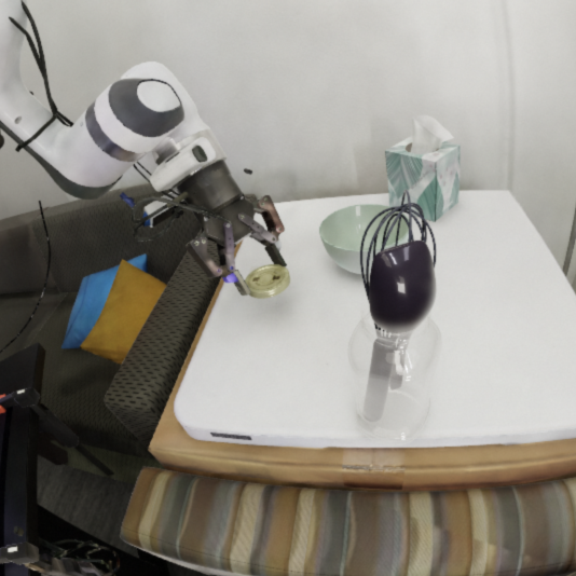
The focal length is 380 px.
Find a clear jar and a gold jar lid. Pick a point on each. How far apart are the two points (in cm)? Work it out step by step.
Clear jar: at (383, 389), depth ~ 31.2 cm
Gold jar lid: at (268, 280), depth ~ 52.6 cm
Difference across the image ~ 14.8 cm
Depth difference = 52.6 - 31.2 = 21.4 cm
Total distance = sqrt(difference across the image**2 + depth difference**2) = sqrt(14.8**2 + 21.4**2) = 26.0 cm
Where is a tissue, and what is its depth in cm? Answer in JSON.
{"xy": [428, 138], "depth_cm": 61.6}
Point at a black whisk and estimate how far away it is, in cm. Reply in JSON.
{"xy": [403, 206], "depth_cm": 24.3}
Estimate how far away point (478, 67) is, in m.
0.700
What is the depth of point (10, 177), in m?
1.220
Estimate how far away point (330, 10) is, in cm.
69.6
